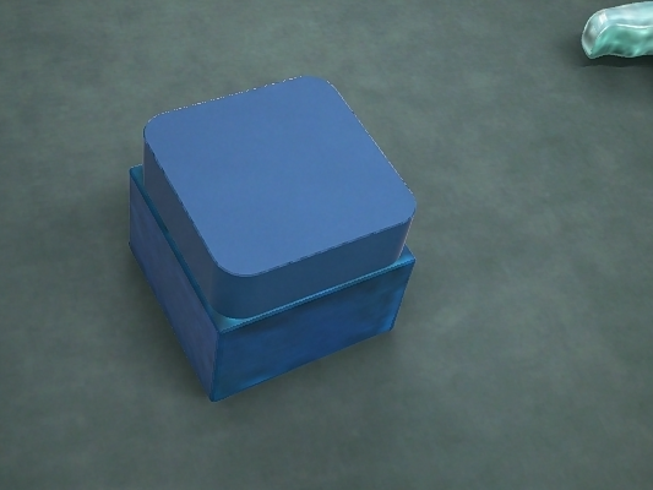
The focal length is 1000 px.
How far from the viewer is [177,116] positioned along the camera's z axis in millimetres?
278

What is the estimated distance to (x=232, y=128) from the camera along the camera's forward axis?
0.913 ft

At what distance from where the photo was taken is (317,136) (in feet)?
0.92

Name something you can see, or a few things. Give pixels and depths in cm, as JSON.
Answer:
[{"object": "blue block", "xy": [315, 234], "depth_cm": 26.0}]

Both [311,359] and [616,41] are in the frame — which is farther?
[616,41]

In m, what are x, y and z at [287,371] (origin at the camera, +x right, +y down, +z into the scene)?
(-0.012, 0.038, 0.299)

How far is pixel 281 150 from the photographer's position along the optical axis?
0.28 metres

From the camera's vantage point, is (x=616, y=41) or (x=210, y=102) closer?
(x=210, y=102)

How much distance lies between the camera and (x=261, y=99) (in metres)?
0.29

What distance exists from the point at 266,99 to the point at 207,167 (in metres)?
0.03

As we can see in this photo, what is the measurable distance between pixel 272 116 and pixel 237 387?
0.258 ft

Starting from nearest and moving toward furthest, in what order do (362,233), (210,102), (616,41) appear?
(362,233) → (210,102) → (616,41)

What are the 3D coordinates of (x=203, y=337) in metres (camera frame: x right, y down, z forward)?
(-0.034, 0.025, 0.275)

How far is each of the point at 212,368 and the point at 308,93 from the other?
0.08 metres

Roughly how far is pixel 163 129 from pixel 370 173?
5.8 cm

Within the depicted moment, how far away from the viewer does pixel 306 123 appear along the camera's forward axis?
284 mm

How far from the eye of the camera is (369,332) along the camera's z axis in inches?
12.08

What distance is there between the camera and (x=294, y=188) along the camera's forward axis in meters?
0.27
